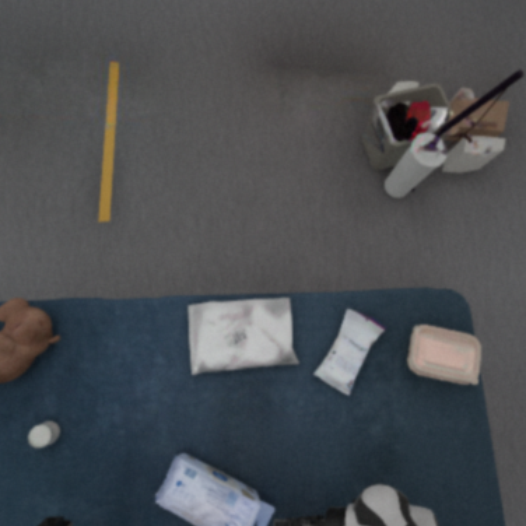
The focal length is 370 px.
Edge to edge, the beige lidded food box at (446, 346) spans 13.2 cm.
The actual length of the beige lidded food box at (446, 346) is close to 19.0 cm.
Side to side, the width of the white plastic bag is about 17.7 cm.
